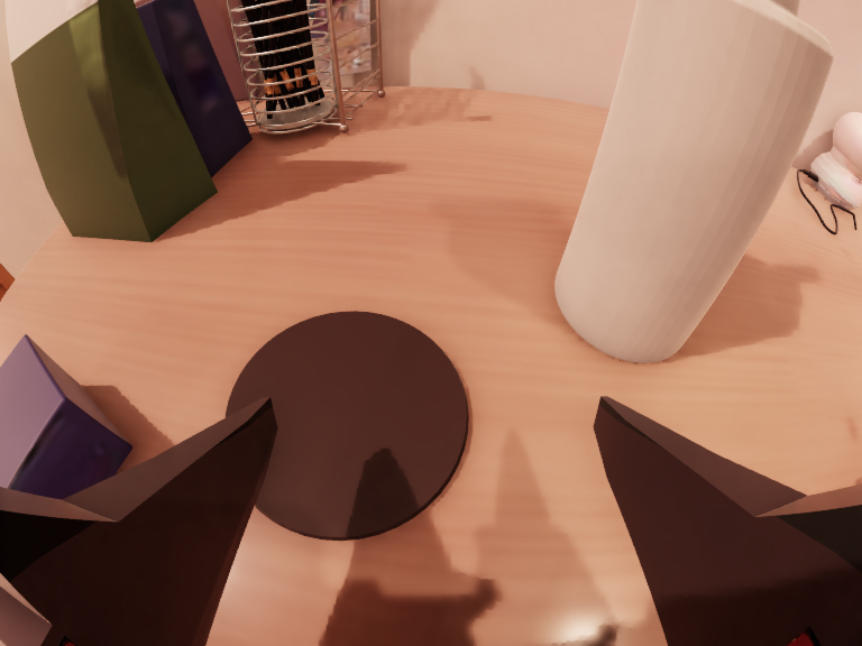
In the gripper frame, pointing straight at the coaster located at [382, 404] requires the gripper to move down.
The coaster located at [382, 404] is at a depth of 13.8 cm.
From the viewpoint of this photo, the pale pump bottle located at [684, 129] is 8.2 cm away.
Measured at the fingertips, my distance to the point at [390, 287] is 9.2 cm.
